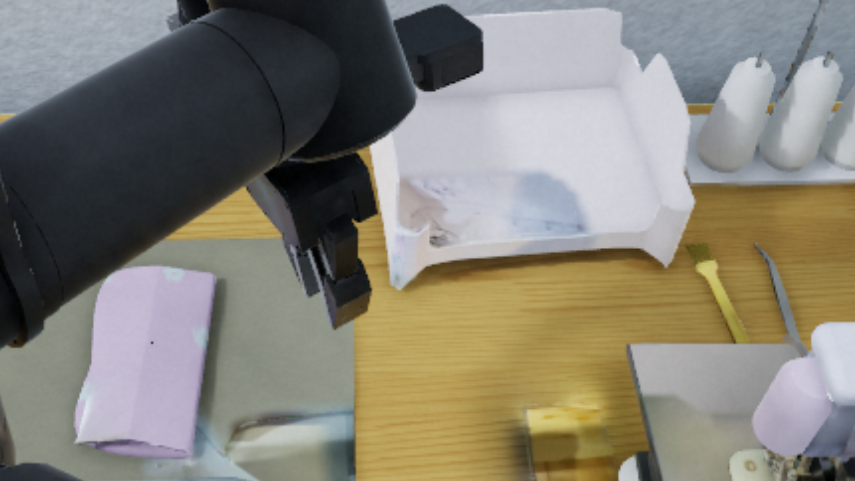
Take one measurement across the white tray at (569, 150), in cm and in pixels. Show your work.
Real span ~ 26.2 cm
Opposite edges: (372, 158), (689, 129)
Apparent span = sqrt((689 - 372)**2 + (158 - 129)**2) = 318 px
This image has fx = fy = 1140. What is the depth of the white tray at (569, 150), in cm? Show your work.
Distance from the camera = focal length * real span / apparent span = 1140 * 26.2 / 318 = 93.9 cm
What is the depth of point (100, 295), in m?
0.91
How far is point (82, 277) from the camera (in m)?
0.44
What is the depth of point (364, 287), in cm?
72.1
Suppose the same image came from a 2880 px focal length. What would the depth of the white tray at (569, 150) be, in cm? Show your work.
Distance from the camera = focal length * real span / apparent span = 2880 * 26.2 / 318 = 237.3 cm
